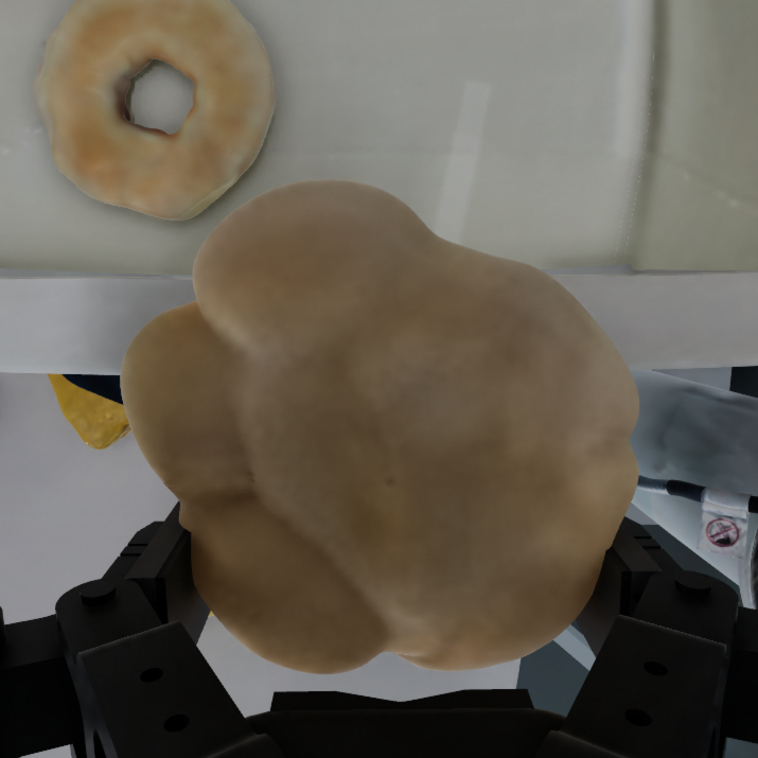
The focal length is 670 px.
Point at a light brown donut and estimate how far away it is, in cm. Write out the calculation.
Position in the image: (112, 11)
Edge pixels: (42, 56), (268, 129)
Size in the image = sqrt((268 - 42)**2 + (129 - 56)**2) = 237 px
Actual size ~ 10.2 cm
Depth = focal length * actual size / size in the image = 670 * 10.2 / 237 = 28.8 cm
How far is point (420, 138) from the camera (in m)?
0.307
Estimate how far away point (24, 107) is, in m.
0.309
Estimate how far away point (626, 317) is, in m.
0.171
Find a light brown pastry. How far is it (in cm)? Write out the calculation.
Position in the image: (325, 364)
Edge pixels: (139, 330), (601, 565)
Size in the image = sqrt((601 - 139)**2 + (565 - 330)**2) = 518 px
Actual size ~ 8.8 cm
Depth = focal length * actual size / size in the image = 670 * 8.8 / 518 = 11.4 cm
